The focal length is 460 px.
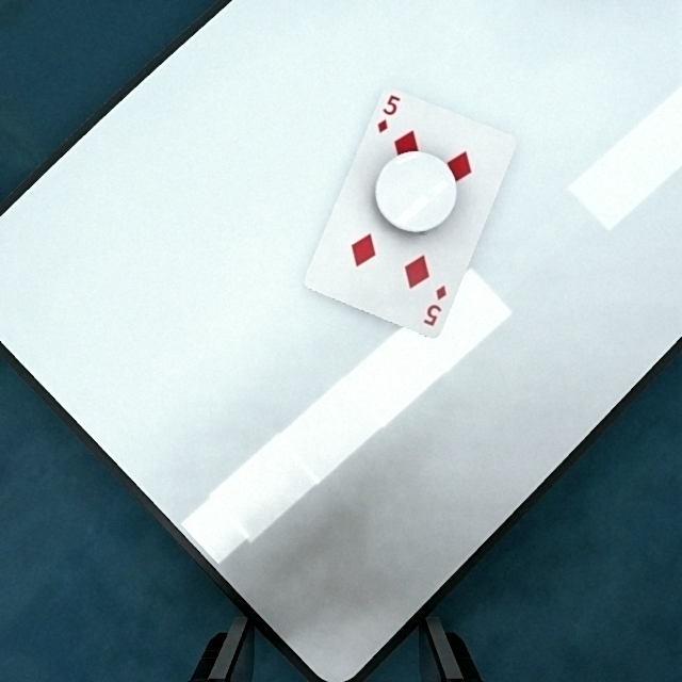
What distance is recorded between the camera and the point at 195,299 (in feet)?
0.58

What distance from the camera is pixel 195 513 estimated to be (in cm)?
17.2

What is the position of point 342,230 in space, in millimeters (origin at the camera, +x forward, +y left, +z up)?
(176, -1, 42)

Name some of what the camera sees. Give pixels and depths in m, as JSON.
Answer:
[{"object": "white disc", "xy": [426, 188], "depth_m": 0.165}]

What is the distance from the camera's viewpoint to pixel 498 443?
17.3 centimetres

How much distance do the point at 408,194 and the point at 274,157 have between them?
0.06 m

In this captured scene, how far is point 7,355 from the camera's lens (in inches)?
6.87

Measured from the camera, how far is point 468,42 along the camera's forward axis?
0.18 m

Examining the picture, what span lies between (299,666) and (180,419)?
0.10 metres

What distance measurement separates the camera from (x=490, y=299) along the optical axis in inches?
6.94

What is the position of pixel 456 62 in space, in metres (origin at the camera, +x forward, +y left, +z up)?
(0.182, -0.046, 0.110)

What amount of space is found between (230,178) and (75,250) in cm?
6.6

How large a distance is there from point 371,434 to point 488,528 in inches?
2.19

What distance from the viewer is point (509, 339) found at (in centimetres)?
17.5

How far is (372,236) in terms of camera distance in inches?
6.91
